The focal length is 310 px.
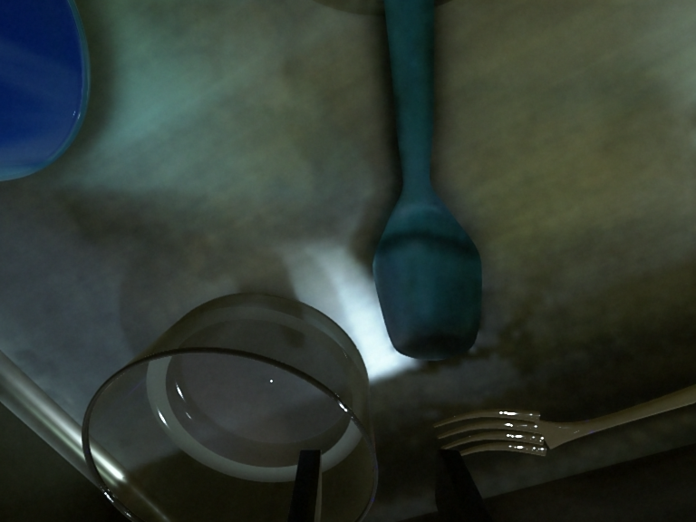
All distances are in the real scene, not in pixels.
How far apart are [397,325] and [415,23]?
104 mm

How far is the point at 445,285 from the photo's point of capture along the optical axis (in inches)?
4.98

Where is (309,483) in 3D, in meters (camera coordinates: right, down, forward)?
(-0.011, 0.066, 0.092)

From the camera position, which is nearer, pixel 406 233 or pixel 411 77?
pixel 411 77

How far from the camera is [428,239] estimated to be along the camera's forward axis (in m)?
0.121

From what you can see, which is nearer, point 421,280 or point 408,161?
point 408,161

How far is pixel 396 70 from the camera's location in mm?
95

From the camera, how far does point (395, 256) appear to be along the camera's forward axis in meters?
0.124

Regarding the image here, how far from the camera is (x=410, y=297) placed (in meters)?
0.130

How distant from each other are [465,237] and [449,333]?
4.3cm

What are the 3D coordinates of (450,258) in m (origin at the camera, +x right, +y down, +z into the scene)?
(0.040, -0.001, 0.122)

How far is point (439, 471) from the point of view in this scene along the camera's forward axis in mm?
103

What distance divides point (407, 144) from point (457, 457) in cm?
10.5

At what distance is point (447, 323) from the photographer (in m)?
0.131

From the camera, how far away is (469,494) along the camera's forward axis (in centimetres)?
8.8

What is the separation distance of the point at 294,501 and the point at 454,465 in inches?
1.96

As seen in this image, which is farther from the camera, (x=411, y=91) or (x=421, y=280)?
(x=421, y=280)

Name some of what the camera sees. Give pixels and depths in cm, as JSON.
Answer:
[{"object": "fork", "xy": [668, 401], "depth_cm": 13.5}, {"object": "teal utensil", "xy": [430, 323], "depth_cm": 13.4}]
